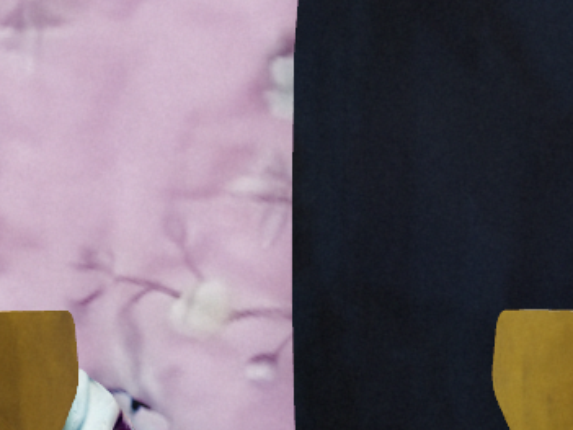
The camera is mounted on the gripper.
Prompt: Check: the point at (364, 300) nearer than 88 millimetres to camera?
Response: no

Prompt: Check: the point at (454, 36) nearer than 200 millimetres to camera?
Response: yes

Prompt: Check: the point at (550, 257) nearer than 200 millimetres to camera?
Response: yes

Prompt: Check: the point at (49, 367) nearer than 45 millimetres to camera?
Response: no

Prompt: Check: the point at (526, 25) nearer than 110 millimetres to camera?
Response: no

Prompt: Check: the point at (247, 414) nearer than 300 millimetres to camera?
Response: yes

